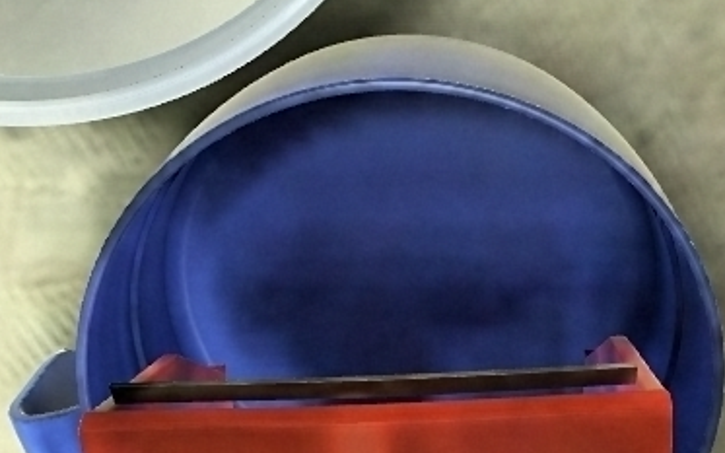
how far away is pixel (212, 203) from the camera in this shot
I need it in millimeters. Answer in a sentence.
Relative to the camera, pixel (212, 203) sits at a depth of 245mm.

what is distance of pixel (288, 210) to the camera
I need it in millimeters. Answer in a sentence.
In camera coordinates, pixel (288, 210) has a depth of 245mm.

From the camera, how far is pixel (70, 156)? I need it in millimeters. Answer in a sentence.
The camera is separated from pixel (70, 156) by 247mm.

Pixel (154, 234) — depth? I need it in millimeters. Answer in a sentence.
Pixel (154, 234) lies at roughly 233mm from the camera.

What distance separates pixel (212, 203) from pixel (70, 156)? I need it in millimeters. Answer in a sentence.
The segment joining pixel (212, 203) and pixel (70, 156) has a length of 28mm.

